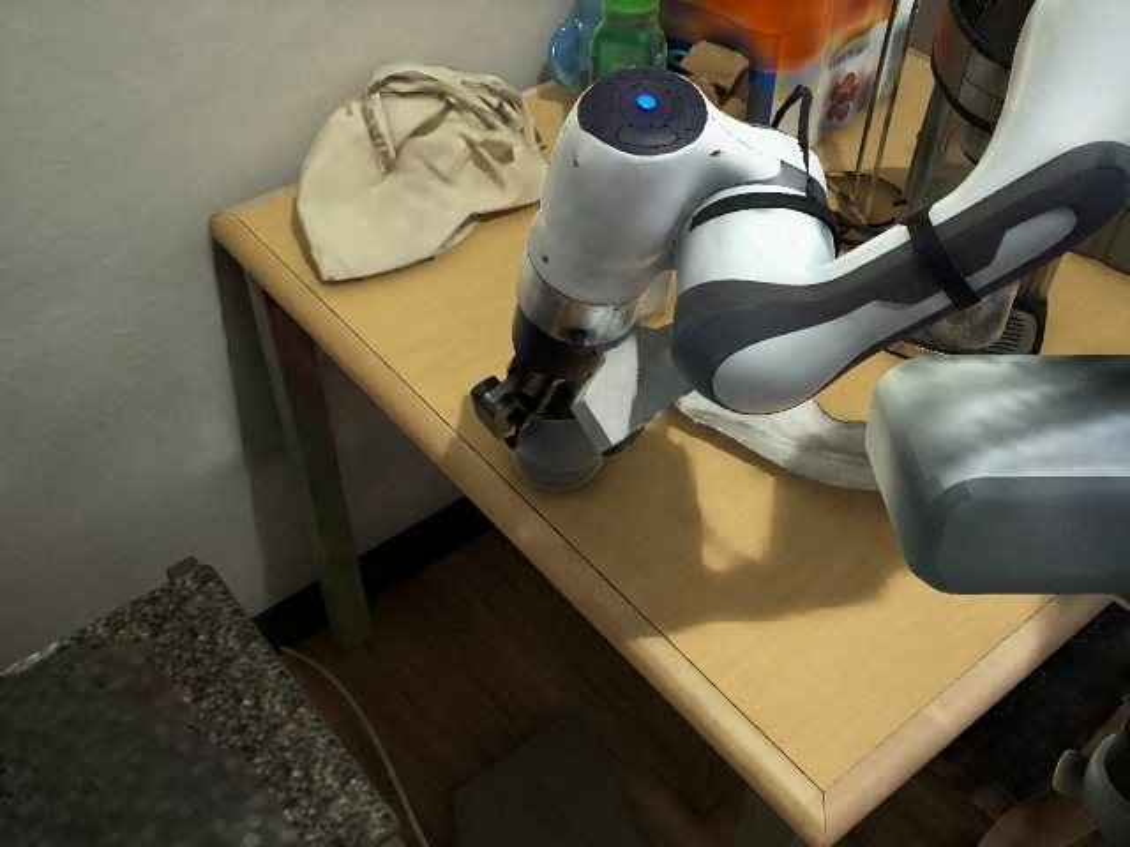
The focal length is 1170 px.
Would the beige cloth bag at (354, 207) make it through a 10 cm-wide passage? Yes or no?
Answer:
no
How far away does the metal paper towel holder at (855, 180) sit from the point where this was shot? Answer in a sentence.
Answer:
From where the picture was taken, the metal paper towel holder at (855, 180) is about 126 cm away.
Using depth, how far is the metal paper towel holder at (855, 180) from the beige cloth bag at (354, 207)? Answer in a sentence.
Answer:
The 3D distance between the metal paper towel holder at (855, 180) and the beige cloth bag at (354, 207) comes to 53 cm.
